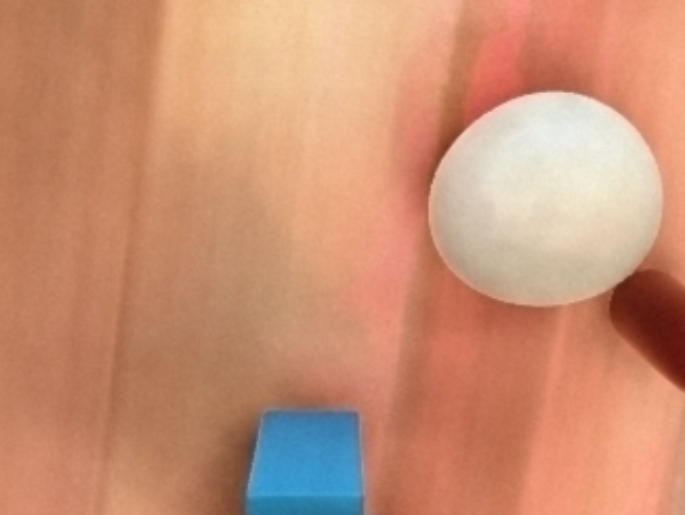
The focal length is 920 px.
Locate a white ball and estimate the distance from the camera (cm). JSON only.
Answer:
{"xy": [541, 204], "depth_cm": 15.2}

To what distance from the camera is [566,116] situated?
15.6 cm

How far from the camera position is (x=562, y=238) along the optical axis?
0.153m

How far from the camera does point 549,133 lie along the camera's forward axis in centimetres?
15.4

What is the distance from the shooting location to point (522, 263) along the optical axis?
15.6 centimetres

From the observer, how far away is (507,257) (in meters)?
0.156

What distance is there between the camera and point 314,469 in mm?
169
